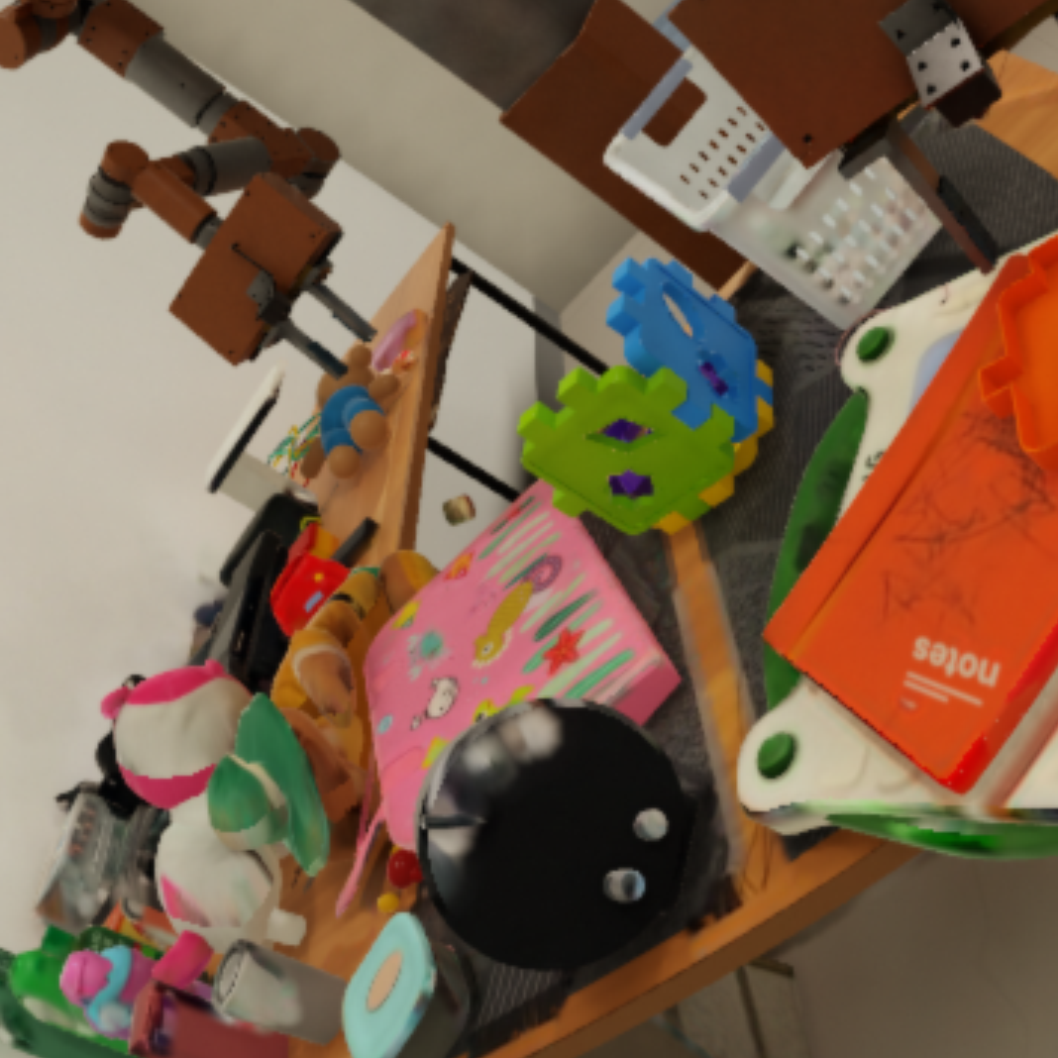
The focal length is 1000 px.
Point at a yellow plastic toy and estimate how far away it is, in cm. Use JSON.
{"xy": [699, 438], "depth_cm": 56.0}
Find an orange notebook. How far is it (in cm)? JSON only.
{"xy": [937, 515], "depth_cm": 38.1}
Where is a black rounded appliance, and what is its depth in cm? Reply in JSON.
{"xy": [527, 818], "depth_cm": 42.2}
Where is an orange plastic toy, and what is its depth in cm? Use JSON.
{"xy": [1050, 304], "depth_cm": 38.0}
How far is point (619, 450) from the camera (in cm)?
57.5
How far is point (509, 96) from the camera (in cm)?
93.5
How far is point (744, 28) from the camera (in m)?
0.363
